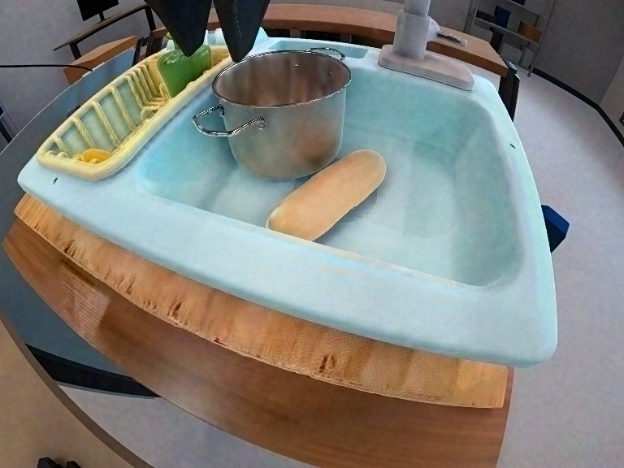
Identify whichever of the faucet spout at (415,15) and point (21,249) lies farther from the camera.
point (21,249)
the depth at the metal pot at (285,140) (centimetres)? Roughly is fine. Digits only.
16
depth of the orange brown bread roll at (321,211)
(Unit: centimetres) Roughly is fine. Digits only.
15
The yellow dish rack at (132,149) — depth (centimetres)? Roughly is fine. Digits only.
13
